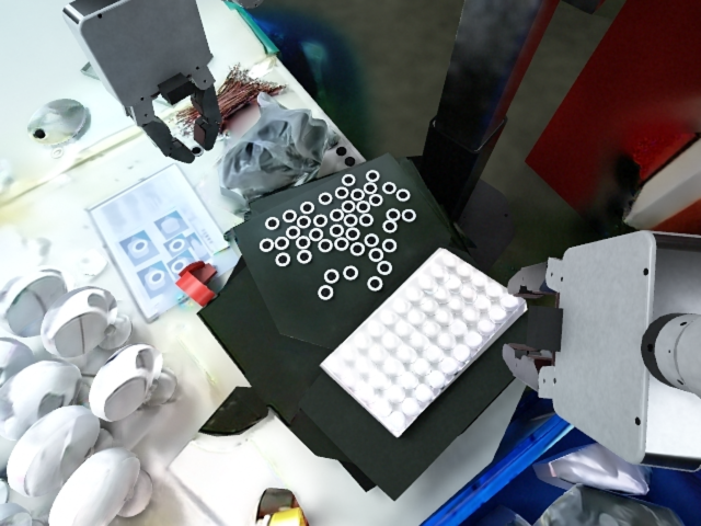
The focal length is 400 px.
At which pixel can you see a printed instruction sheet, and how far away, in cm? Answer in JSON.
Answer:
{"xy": [164, 225], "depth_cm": 84.7}

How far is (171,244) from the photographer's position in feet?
2.721

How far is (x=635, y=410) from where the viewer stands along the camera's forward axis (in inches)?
10.06

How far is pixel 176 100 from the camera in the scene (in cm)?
58.5

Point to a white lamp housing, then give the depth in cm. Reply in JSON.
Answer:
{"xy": [114, 494], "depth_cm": 61.1}

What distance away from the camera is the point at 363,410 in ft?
2.047

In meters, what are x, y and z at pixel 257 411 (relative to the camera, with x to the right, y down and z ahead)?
(-0.160, 0.257, 0.687)

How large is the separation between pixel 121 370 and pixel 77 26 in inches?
18.35

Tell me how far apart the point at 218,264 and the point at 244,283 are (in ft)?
0.323

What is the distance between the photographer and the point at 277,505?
636 millimetres

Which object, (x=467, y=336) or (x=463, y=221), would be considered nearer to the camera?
(x=467, y=336)

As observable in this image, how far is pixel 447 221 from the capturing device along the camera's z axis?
774 mm

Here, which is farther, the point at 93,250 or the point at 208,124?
the point at 93,250

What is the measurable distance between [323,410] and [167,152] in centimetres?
49.8

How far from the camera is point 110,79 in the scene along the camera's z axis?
517mm

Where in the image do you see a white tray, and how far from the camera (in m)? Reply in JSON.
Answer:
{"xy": [409, 366], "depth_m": 0.613}

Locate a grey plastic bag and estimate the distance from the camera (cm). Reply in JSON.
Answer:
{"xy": [256, 172], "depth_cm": 80.1}

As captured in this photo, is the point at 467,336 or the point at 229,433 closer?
the point at 467,336

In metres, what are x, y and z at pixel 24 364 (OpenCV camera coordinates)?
(-0.579, 0.180, 0.705)

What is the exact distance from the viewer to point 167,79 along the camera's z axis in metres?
0.577

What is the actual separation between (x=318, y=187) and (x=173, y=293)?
0.357 metres
